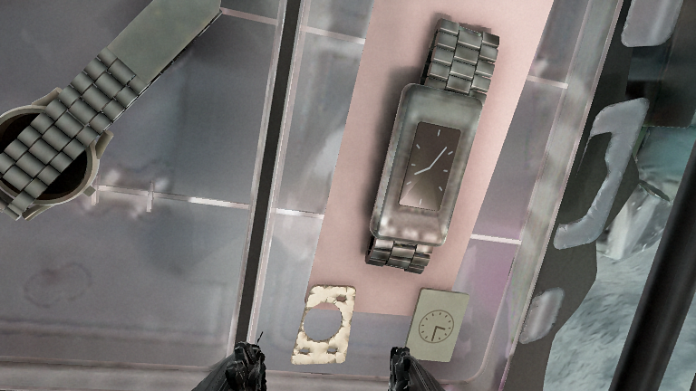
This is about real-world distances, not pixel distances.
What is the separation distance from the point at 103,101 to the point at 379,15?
8.1cm

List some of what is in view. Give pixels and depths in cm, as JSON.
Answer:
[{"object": "round wristwatch", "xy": [43, 166], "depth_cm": 12.8}, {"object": "rectangular silver watch", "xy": [404, 201], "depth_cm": 14.6}, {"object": "beige plate", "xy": [318, 355], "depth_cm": 16.7}, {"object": "rectangular clock-face plate", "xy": [443, 325], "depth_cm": 17.3}]

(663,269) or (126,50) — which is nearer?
(126,50)

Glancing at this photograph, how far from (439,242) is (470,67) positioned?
0.179 feet

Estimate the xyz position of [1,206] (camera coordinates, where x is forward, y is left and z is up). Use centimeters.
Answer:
(12.9, 9.3, -0.3)

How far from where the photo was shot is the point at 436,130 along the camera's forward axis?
142mm

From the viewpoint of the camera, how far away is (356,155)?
15.2 centimetres

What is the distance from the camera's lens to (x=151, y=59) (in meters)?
0.125

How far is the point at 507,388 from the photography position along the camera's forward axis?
0.631 feet

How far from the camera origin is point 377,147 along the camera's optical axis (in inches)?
6.02

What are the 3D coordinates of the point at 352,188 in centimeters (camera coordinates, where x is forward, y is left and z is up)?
(15.5, -0.1, 0.2)

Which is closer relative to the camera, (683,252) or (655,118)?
(683,252)

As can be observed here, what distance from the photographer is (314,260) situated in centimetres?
15.9

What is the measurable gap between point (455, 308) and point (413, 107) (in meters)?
0.077

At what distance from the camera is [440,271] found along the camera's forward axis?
6.67 inches

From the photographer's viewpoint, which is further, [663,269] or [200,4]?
[663,269]

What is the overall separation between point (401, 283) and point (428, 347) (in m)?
0.027

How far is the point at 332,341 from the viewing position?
167 millimetres
